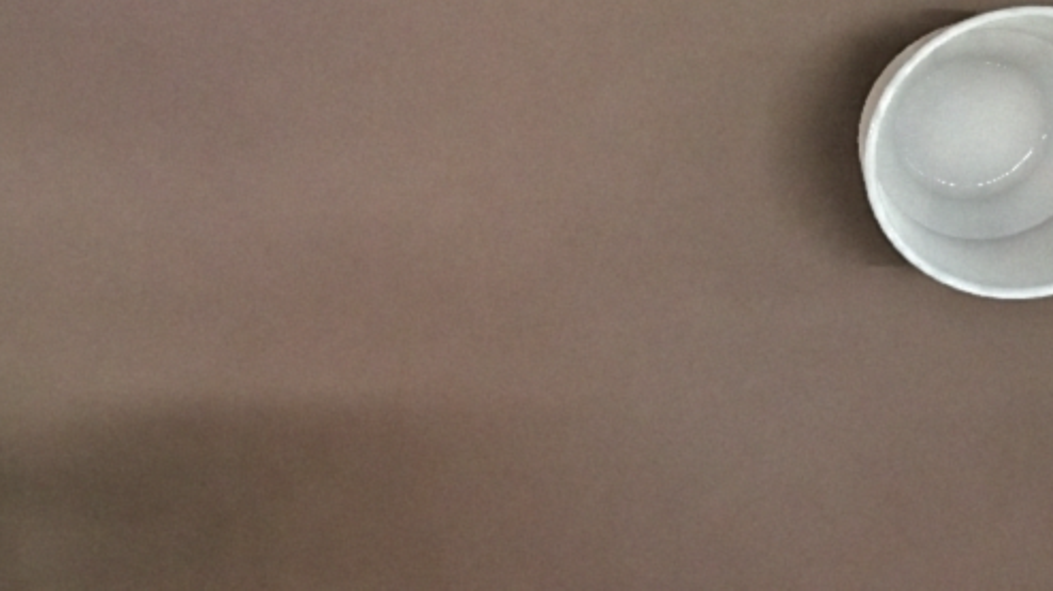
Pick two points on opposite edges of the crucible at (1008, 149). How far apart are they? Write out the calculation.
Real size ≈ 4.2 cm
Edge pixels: (1008, 9), (1008, 298)
Size in pixels = 298 - 9 = 289 px
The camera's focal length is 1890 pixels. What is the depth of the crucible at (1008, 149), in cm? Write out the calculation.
Depth = focal length · real size / size in pixels = 1890 · 4.2 / 289 = 27.5 cm
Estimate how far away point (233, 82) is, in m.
0.300
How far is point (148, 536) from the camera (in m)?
0.309
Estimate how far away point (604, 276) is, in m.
0.302
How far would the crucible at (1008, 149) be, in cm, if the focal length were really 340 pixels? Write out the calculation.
Depth = focal length · real size / size in pixels = 340 · 4.2 / 289 = 4.9 cm
